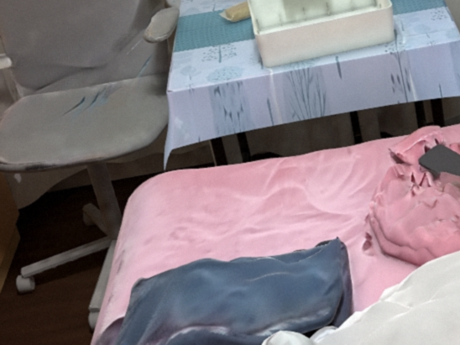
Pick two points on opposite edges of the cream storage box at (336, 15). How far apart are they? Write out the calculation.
Physical size ~ 34.5 cm
Endpoints: (254, 33), (391, 4)
Size in pixels = sqrt((391 - 254)**2 + (33 - 4)**2) = 140 px
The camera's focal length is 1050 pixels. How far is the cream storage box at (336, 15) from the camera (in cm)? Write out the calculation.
Depth = focal length * physical size / size in pixels = 1050 * 34.5 / 140 = 258.8 cm
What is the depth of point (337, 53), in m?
2.429
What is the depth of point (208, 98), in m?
2.416
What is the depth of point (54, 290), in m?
3.017
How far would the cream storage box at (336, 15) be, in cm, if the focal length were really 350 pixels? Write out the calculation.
Depth = focal length * physical size / size in pixels = 350 * 34.5 / 140 = 86.2 cm
